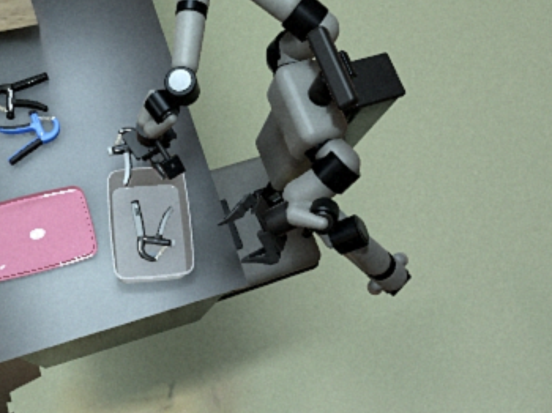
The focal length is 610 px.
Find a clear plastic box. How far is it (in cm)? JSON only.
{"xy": [161, 199], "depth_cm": 153.9}
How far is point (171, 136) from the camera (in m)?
1.32
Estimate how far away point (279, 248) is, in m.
1.18
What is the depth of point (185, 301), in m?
1.47
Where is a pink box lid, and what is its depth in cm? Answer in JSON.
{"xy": [14, 243], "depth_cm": 145.5}
